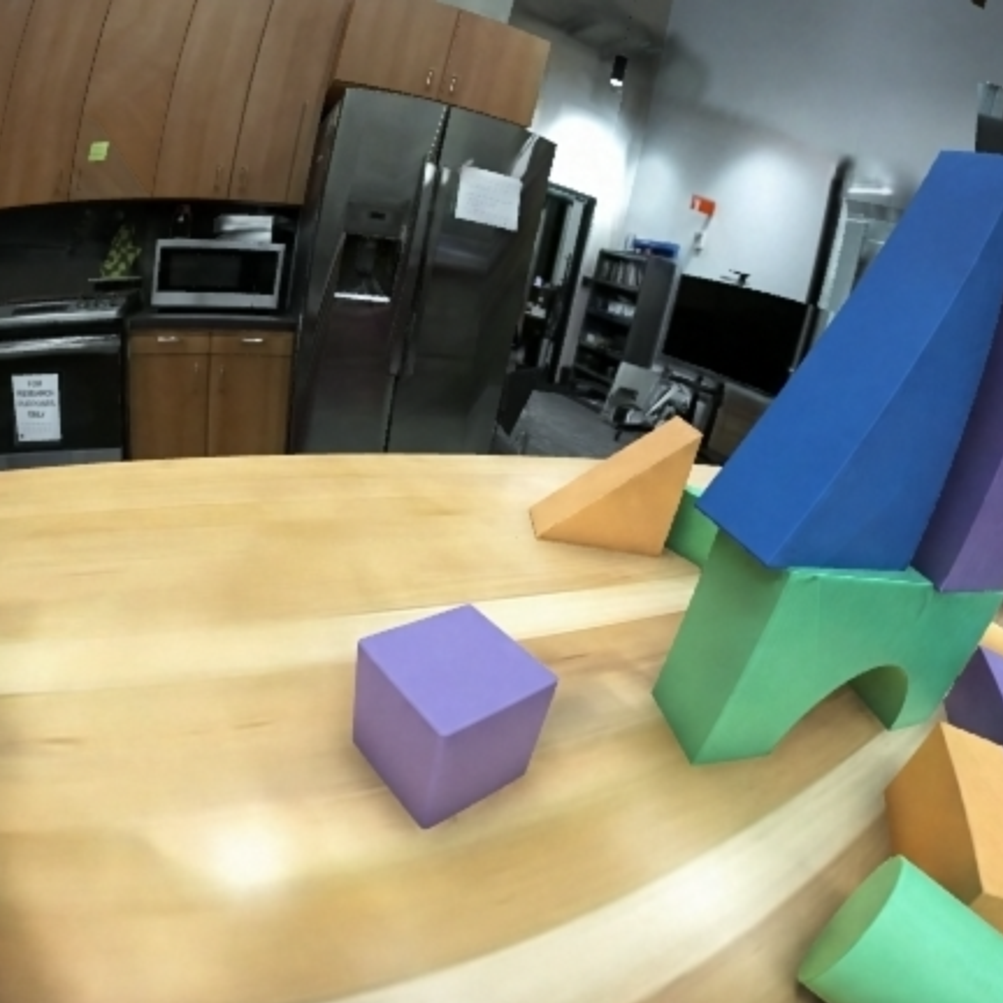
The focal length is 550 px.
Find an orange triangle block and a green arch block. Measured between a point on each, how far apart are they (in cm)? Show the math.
Orange triangle block: at (632, 498), depth ~ 28.0 cm
Green arch block: at (908, 646), depth ~ 15.9 cm
Offset across the image ~ 10.1 cm
Depth offset = 28.0 - 15.9 = 12.1 cm
Total distance = sqrt(offset across the image**2 + depth offset**2) = sqrt(10.1**2 + 12.1**2) = 15.8 cm
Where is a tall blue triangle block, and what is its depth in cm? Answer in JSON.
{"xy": [843, 412], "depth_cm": 12.3}
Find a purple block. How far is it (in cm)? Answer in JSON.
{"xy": [421, 704], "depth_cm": 11.9}
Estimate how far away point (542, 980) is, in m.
0.097
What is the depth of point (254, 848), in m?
0.114
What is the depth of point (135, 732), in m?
0.133
